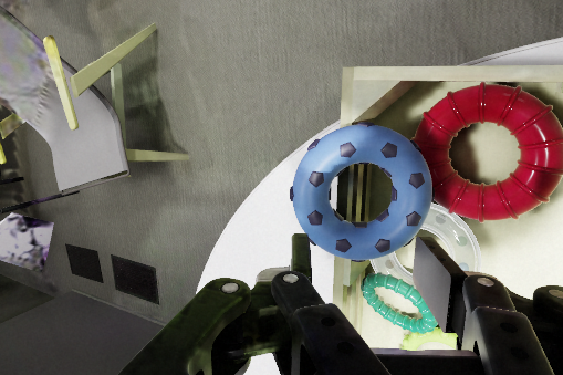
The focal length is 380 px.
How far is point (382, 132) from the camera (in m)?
0.247
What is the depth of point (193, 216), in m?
1.988
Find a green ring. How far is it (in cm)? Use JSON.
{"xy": [416, 323], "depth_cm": 30.2}
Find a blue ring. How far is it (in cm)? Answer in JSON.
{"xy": [329, 229], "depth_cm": 25.6}
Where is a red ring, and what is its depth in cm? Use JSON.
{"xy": [535, 125], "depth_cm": 23.1}
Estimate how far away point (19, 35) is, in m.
1.402
